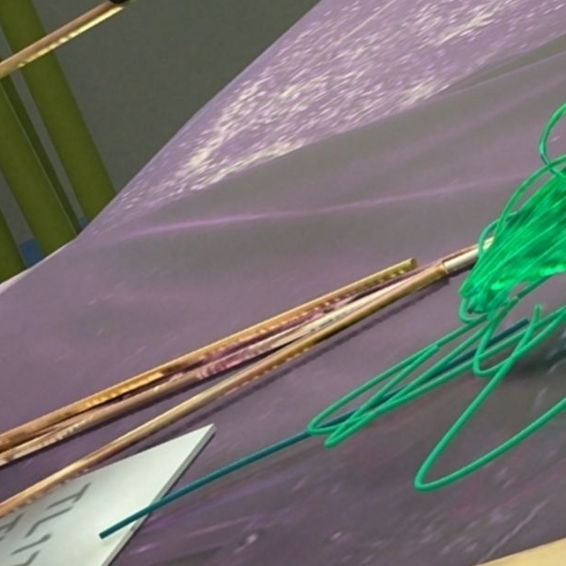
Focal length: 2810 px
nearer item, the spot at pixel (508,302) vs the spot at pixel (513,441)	The spot at pixel (513,441)
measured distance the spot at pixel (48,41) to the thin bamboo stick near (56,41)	0.2 centimeters
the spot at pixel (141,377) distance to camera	71.4 centimeters
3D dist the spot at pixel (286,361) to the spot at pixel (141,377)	6.1 centimeters
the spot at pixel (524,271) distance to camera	55.6 centimeters
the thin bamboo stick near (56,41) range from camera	64.3 centimeters
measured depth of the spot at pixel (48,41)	64.4 centimeters
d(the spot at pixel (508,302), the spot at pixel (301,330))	11.0 centimeters
